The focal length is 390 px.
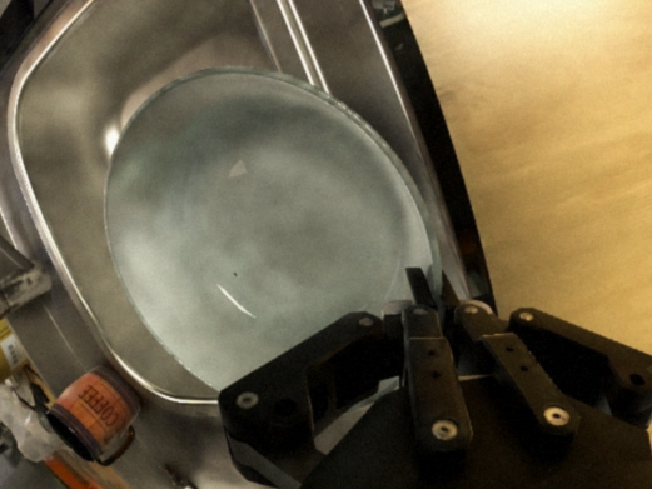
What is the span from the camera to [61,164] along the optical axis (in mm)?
406

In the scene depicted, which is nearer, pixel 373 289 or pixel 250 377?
pixel 250 377

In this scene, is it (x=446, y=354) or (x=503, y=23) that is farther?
(x=503, y=23)

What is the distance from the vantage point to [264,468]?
8.0 cm

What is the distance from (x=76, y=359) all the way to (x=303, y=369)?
54.3cm

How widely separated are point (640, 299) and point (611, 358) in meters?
0.190

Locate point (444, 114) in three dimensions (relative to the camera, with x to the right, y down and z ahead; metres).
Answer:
(0.069, -0.076, 0.211)

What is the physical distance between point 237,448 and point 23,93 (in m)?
0.446

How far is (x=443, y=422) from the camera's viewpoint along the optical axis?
0.070 meters

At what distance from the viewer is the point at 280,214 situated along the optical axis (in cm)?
21.8

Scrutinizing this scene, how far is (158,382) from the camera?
435 mm

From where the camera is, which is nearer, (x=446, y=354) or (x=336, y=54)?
(x=446, y=354)

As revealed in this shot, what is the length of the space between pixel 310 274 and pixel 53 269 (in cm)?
38.1

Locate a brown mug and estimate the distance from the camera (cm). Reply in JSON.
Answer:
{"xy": [74, 412], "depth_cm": 36.9}

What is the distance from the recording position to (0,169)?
14.88 inches

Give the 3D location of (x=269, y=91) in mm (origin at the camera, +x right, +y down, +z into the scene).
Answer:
(-27, -71, 169)

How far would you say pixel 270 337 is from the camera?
0.808ft

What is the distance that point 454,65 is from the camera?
0.647ft
